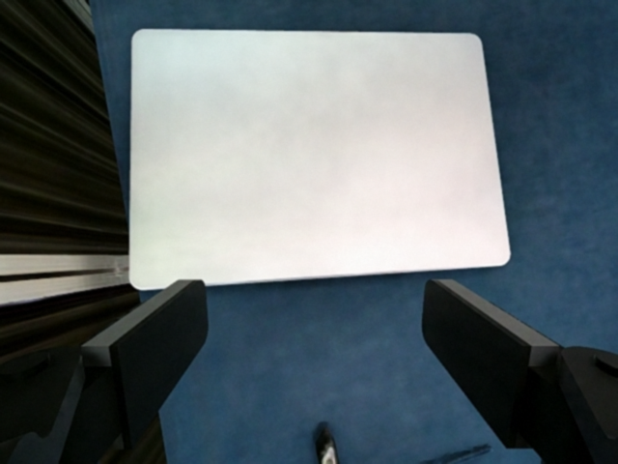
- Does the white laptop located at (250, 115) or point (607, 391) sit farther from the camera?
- the white laptop located at (250, 115)
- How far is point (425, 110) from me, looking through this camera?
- 20.8 cm
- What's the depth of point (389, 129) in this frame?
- 20.4 cm
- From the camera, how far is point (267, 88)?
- 20.0 cm
